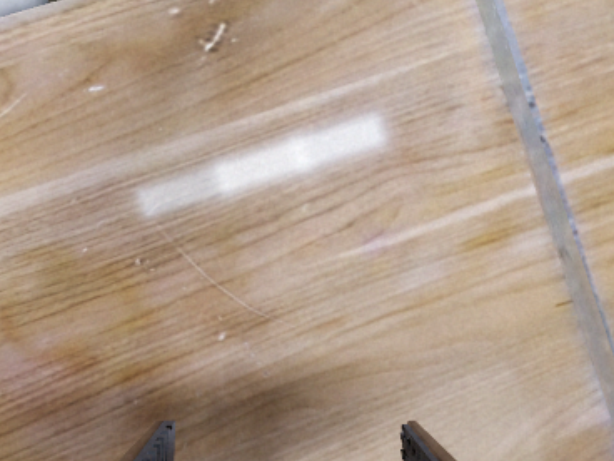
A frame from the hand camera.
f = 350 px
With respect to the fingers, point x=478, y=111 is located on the right.
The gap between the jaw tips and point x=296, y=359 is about 4.6 inches.
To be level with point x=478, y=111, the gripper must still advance 4.0 inches.
